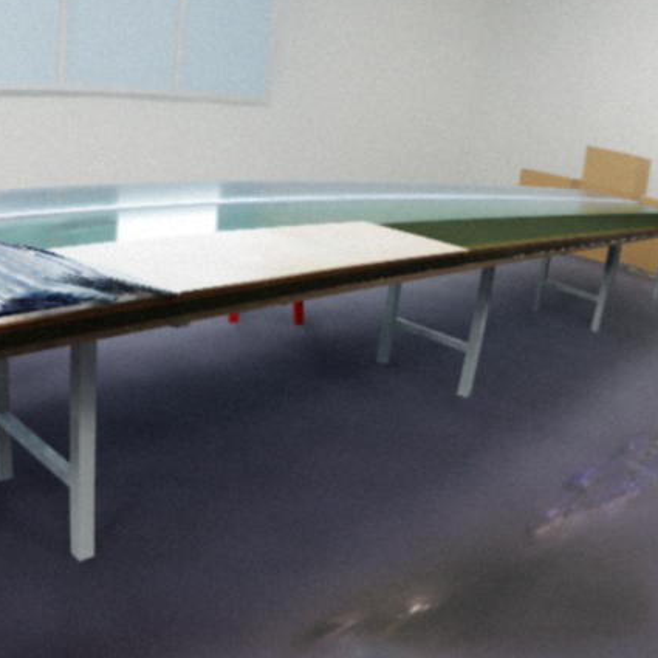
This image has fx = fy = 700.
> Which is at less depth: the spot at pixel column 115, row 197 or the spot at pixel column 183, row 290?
the spot at pixel column 183, row 290
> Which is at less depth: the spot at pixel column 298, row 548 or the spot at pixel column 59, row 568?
the spot at pixel column 59, row 568
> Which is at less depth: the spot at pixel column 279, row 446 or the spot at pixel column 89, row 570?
the spot at pixel column 89, row 570
